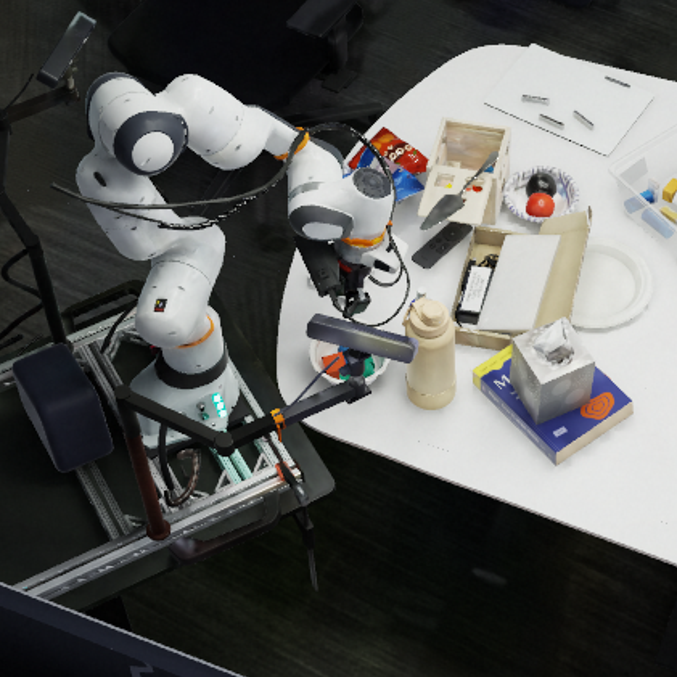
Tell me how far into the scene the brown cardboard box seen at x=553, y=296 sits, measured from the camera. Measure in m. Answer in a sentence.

The brown cardboard box seen at x=553, y=296 appears at a camera distance of 3.5 meters.

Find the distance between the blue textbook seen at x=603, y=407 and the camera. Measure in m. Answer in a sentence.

From where the picture was taken, the blue textbook seen at x=603, y=407 is about 3.4 meters away.

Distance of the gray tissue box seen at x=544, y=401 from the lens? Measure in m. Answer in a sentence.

As far as I can tell, the gray tissue box seen at x=544, y=401 is 3.3 meters from the camera.

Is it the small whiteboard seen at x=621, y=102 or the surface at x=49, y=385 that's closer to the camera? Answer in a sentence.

When the small whiteboard seen at x=621, y=102 and the surface at x=49, y=385 are compared by distance to the camera, the closer is the surface at x=49, y=385.

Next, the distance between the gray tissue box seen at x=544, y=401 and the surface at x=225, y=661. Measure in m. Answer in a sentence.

The estimated distance from the surface at x=225, y=661 to the gray tissue box seen at x=544, y=401 is 1.1 meters.

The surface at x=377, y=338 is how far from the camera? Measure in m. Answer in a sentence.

From the lens, the surface at x=377, y=338 is about 2.9 meters away.

